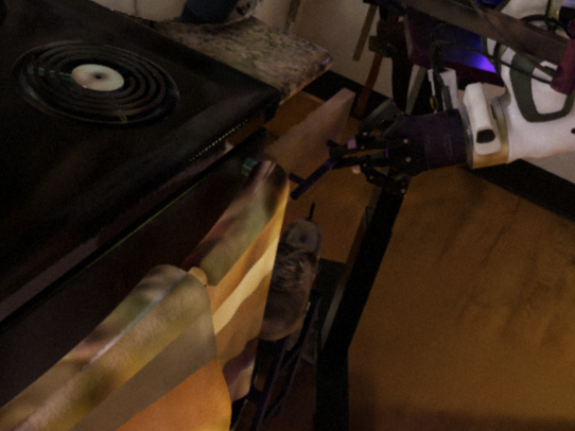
The depth of the spot at [298, 233] is 184.8 centimeters.
In the real scene, the spot at [189, 330] and the spot at [552, 112] are separated by 59.2 centimeters, point to point.
The distance from the camera to the spot at [552, 112] is 120.4 centimeters.
